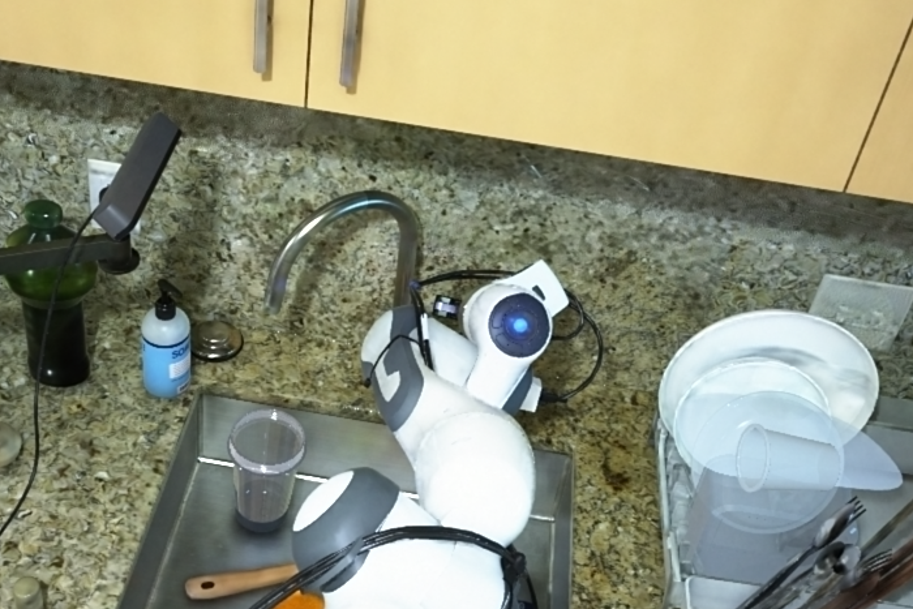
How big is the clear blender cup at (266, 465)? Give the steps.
Real span: about 17.7 cm
Opposite edges: (266, 408), (266, 532)
Apparent span = 532 - 408 = 124 px
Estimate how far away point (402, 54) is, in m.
1.146
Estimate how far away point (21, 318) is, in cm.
176.7
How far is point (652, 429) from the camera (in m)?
1.667
